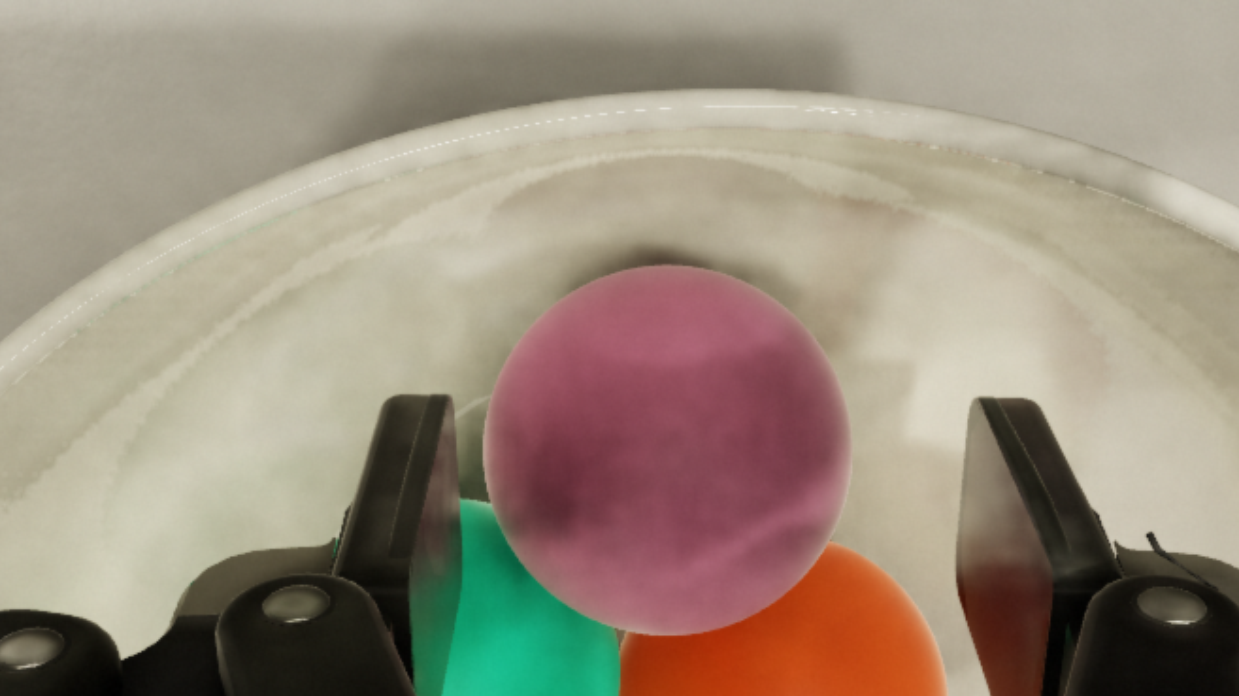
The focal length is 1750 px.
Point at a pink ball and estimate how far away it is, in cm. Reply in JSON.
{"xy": [604, 455], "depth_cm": 17.0}
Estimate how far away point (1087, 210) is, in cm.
15.8
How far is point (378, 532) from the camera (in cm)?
14.4
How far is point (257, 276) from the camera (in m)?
0.172
